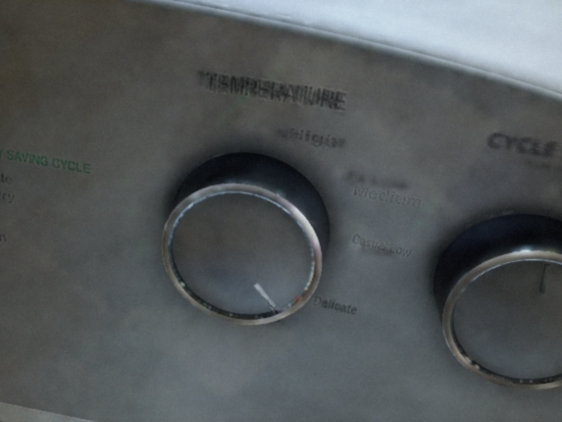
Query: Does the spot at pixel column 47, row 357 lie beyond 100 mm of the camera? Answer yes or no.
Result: Yes
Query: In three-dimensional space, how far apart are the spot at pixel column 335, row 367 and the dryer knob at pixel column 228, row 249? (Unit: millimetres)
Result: 70 mm
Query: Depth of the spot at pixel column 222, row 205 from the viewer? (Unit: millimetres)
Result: 217 mm
